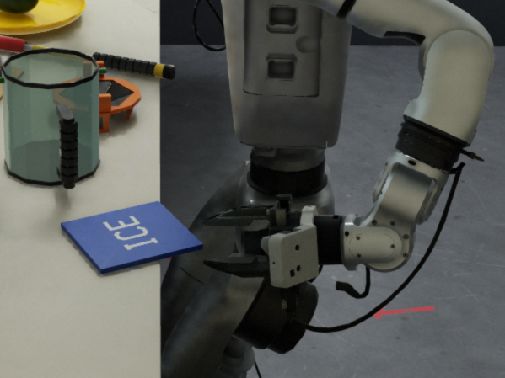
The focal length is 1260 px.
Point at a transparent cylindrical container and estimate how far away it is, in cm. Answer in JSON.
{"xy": [33, 109], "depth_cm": 133.9}
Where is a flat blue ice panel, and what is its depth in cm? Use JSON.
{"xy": [144, 243], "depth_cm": 126.4}
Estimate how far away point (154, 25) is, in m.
1.831
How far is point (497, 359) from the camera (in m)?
2.489
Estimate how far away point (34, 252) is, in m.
1.253
